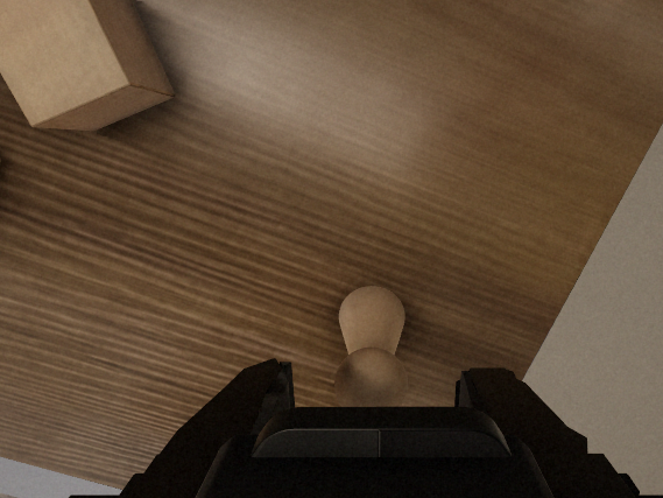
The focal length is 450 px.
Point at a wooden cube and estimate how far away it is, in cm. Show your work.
Pixel: (64, 40)
Edges: (5, 83), (140, 18)
Apparent size = sqrt((140 - 5)^2 + (83 - 18)^2) = 150 px
True size: about 4.1 cm
Distance from the camera = focal length * true size / apparent size = 450 * 4.1 / 150 = 12.3 cm
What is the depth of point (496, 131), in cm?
14.8
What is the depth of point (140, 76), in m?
0.12
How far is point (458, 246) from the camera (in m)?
0.16
